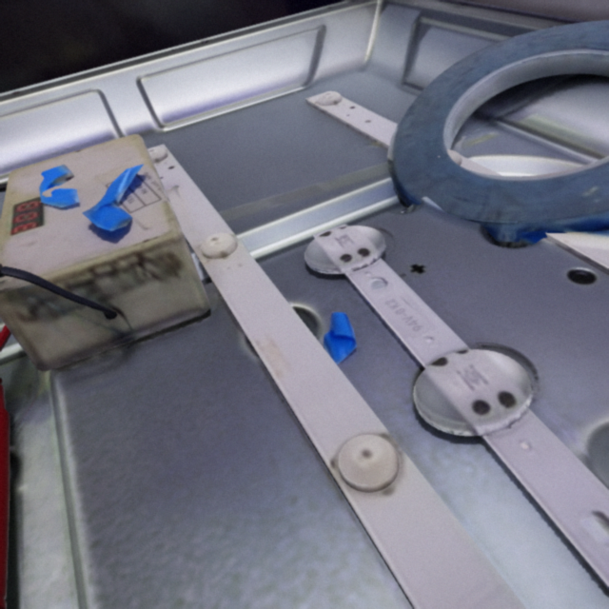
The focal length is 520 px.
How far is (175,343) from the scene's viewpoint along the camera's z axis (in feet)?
0.542

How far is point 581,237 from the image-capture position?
175mm

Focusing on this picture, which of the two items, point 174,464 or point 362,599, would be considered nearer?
point 362,599

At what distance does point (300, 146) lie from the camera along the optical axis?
26.9 centimetres

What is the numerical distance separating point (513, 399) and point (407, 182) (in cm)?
12.4

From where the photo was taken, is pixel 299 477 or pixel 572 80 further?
pixel 572 80

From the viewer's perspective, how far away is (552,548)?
103 millimetres

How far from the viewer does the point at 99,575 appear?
4.40 inches

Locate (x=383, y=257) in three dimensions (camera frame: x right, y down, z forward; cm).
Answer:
(2.8, -1.7, 18.4)

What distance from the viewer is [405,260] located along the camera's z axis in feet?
0.594

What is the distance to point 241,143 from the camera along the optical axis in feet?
0.928

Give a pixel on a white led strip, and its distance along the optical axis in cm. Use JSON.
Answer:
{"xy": [353, 116], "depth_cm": 28.4}

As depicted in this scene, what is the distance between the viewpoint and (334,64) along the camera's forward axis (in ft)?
1.150

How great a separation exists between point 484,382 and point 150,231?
4.04 inches

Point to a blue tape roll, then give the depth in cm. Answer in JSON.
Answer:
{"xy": [543, 51], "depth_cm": 23.5}

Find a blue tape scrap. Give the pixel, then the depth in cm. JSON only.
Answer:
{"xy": [62, 200], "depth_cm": 17.6}

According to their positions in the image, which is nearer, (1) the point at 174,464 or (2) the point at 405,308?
(1) the point at 174,464

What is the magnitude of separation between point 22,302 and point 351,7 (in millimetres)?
322

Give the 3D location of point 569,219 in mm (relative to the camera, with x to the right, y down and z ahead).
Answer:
(89, -29, 174)

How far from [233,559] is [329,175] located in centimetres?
17.4
